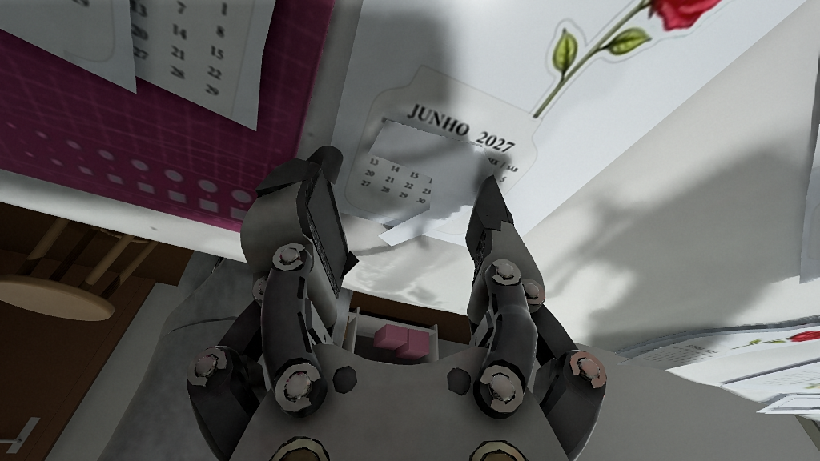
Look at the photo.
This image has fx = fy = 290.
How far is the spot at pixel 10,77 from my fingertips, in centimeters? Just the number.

14.6

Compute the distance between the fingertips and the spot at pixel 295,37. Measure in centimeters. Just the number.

6.8

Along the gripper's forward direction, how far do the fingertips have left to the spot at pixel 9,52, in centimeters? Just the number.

0.6

